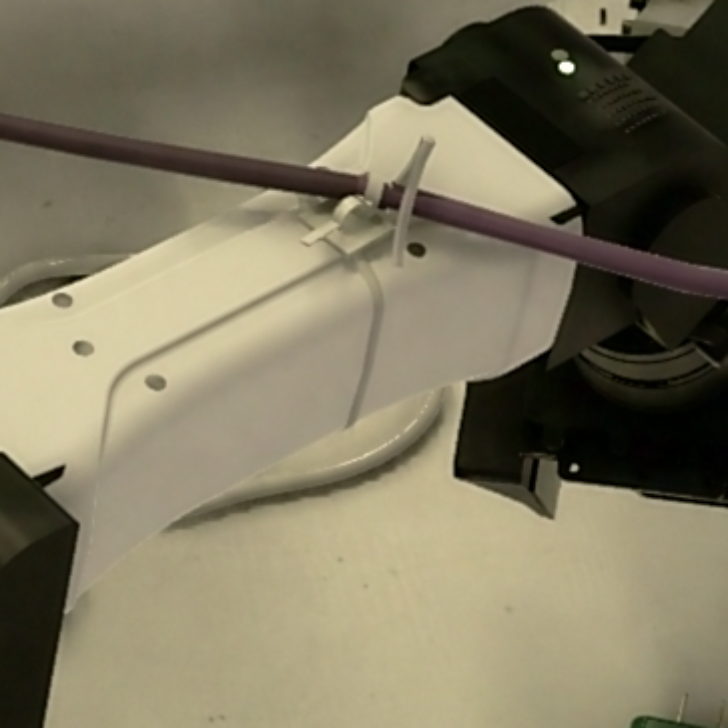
pixel <662, 584> depth beyond pixel <564, 217> (metres) = 0.38
3D dist pixel <724, 331> to the white power cord near <251, 490> (metres) = 0.34
camera range to the white power cord near <251, 490> (metres) = 1.46
pixel <724, 331> vs pixel <414, 482> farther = pixel <414, 482>
spatial distance pixel <594, 111> to pixel <414, 482> (metres) = 0.39
deeper of pixel <646, 538> and pixel <408, 253> = pixel <646, 538>
lens-to-pixel <594, 111> distance (metres) = 1.09
